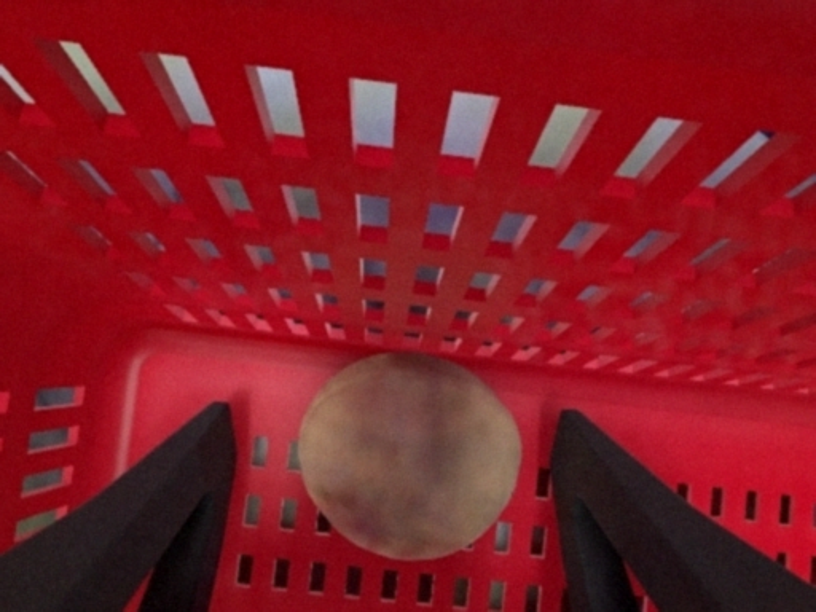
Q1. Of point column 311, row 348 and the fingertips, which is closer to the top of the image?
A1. Point column 311, row 348 is closer to the top edge than the fingertips.

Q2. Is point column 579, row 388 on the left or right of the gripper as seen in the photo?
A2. It's right for point column 579, row 388.

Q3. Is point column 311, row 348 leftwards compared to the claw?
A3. Yep

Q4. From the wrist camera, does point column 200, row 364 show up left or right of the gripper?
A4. Left, no doubt.

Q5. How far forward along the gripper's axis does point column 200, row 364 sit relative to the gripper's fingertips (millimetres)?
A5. It's 17 millimetres.

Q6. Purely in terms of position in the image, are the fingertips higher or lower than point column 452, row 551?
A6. In the image, the fingertips appear higher than point column 452, row 551.

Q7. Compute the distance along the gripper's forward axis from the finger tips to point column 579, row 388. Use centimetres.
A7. Roughly 1.5 centimetres ahead of the tips.

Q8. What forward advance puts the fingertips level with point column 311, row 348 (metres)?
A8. Still 0.019 metres.

